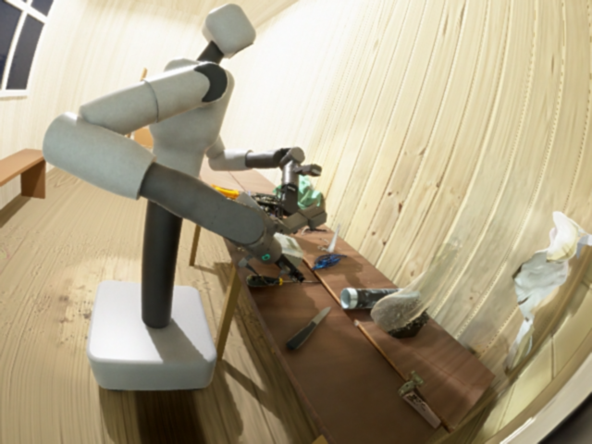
depth from camera for the spot at pixel <335, 185> Roughly 112.4 cm
hey which is further back, the spot at pixel <368, 6> or the white plastic bag located at <530, 281> The spot at pixel <368, 6>
Between the black handled knife located at <300, 337> and the spot at pixel <368, 6>, how far is it? Roughly 151.0 cm
Along the viewing direction, how far away is the metal bracket located at <414, 376>? Roughly 43.2 cm
checking depth order, the black handled knife located at <300, 337> or the spot at pixel <417, 103> nearer the camera? The black handled knife located at <300, 337>
Which one's nearer, the spot at pixel <495, 329> or the spot at pixel <184, 110>? The spot at pixel <184, 110>
Measure how far the spot at pixel <184, 110> and the white plastic bag located at <530, 281> are from each other. Roughly 82.0 cm
Quick one: depth of the spot at pixel <267, 293>? Roughly 53.9 cm
